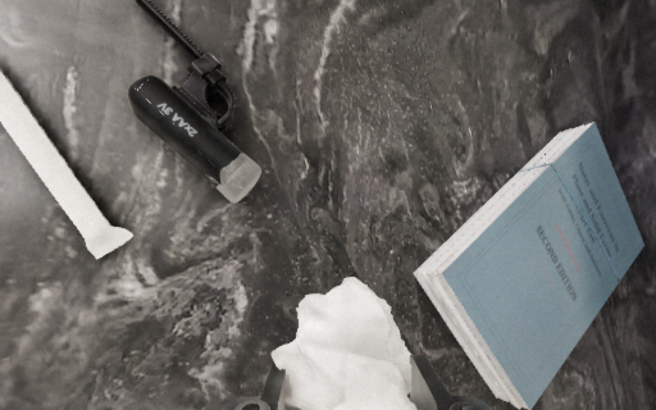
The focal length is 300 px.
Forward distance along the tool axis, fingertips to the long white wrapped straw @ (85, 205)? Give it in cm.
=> Roughly 2.5 cm ahead of the tips.
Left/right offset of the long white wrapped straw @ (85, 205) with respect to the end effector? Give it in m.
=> Just about 0.145 m to the left.
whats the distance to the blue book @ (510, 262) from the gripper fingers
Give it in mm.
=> It's 185 mm.
